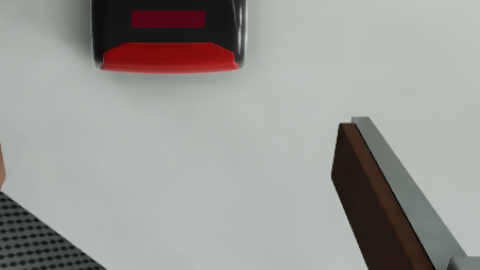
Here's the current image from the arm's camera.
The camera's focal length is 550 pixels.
Query: would 100 millimeters of forward travel leave the gripper short of the spot at (82, 149)
1: Yes
2: No
Result: 2
Query: How far ahead of the fingertips, along the approach axis, is the spot at (0, 100)?
1: 17 millimeters
2: 72 millimeters
3: 35 millimeters
4: 146 millimeters
Result: 2
Query: Is the spot at (0, 100) left or right of the robot hand?
1: right
2: left
Result: 2
Query: teleop check: sideways distance from claw to the spot at (82, 149)?
1: 33 millimeters to the left
2: 33 millimeters to the right
Result: 1
